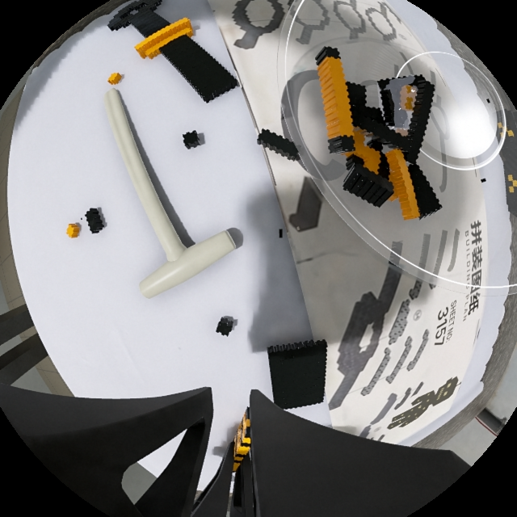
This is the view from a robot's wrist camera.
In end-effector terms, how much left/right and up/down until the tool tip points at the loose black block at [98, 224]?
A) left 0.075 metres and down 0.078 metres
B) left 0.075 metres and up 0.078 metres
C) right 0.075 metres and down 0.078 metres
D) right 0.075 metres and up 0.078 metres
B
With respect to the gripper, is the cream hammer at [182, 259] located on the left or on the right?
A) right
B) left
B
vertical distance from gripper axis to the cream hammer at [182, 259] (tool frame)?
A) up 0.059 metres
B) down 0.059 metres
A
